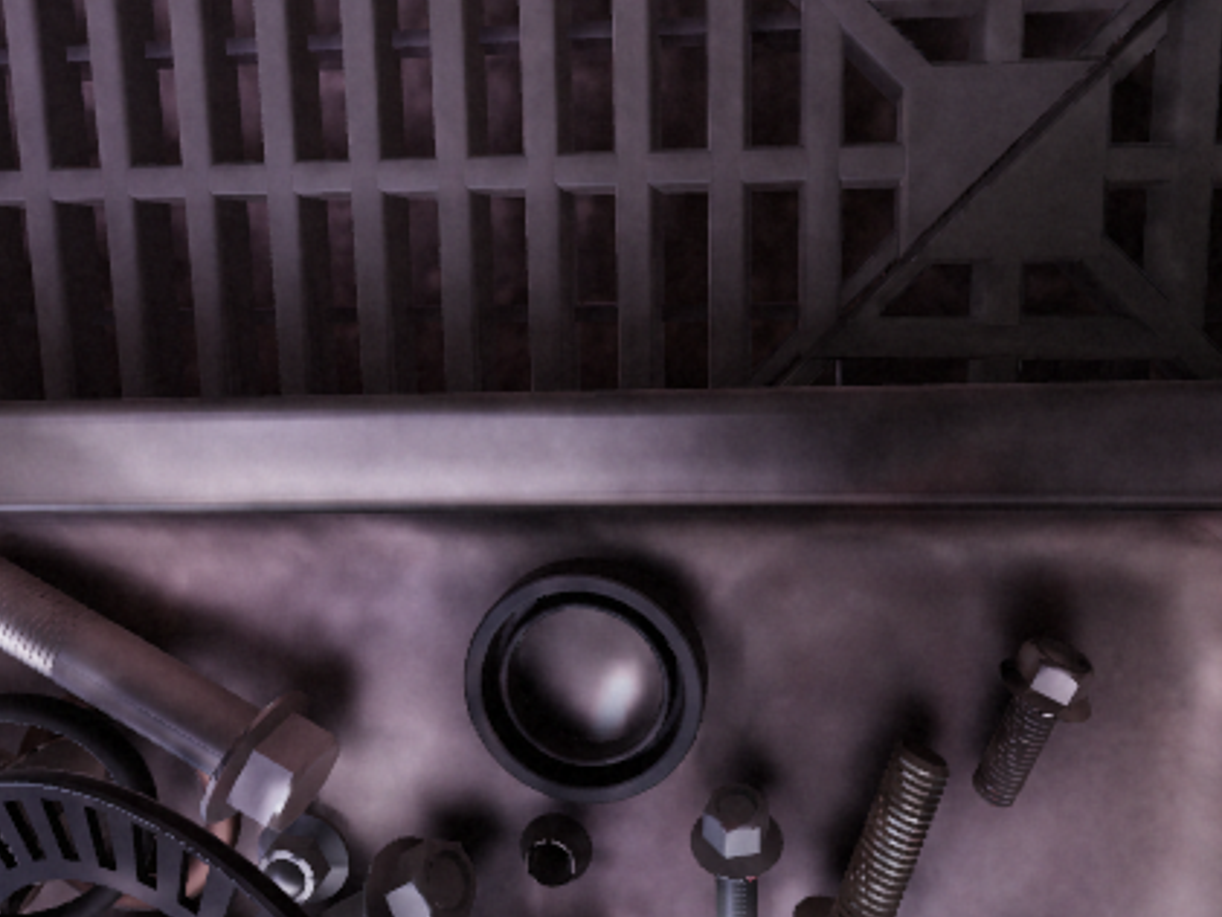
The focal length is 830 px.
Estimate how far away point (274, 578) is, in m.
0.126
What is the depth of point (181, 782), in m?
0.132
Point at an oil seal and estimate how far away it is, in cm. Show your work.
Location: (506, 703)
Opposite edges: (586, 557), (586, 803)
Span in pixels = 803 - 557 = 246 px
True span ≈ 3.5 cm
Depth = focal length * true span / span in pixels = 830 * 3.5 / 246 = 11.8 cm
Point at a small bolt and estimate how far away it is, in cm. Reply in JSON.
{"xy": [730, 813], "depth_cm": 11.3}
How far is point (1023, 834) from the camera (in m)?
0.119
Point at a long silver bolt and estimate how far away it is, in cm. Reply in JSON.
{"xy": [259, 773], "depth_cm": 11.2}
